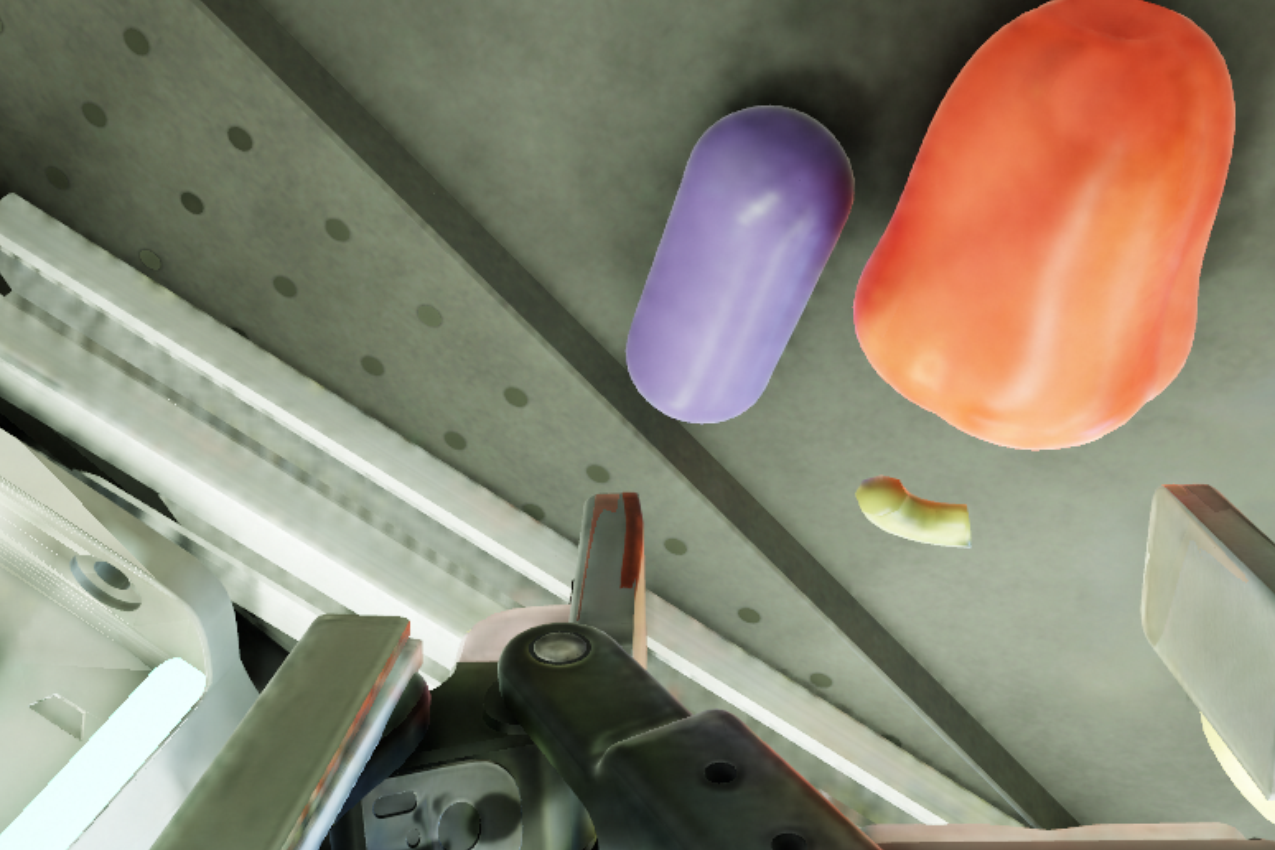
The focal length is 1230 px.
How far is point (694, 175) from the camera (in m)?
0.20
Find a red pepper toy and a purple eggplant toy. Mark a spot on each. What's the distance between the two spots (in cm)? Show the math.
Red pepper toy: pixel (1099, 231), depth: about 16.6 cm
Purple eggplant toy: pixel (699, 325), depth: about 21.7 cm
Gap in the image plane: about 5.2 cm
Depth gap = 21.7 - 16.6 = 5.1 cm
Total distance = sqrt(gap in the image plane^2 + depth gap^2) = sqrt(5.2^2 + 5.1^2) = 7.3 cm
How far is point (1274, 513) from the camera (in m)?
0.24
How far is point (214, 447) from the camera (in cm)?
26.6
